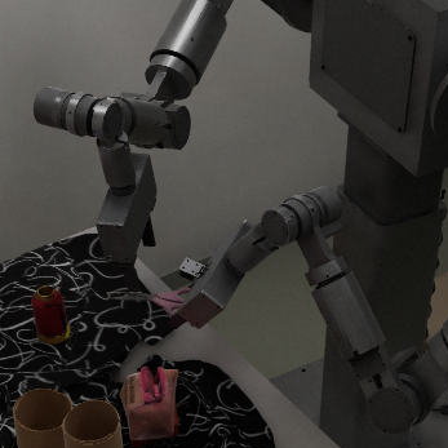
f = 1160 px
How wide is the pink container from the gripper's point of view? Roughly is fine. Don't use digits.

eight centimetres

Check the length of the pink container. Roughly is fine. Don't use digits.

twelve centimetres

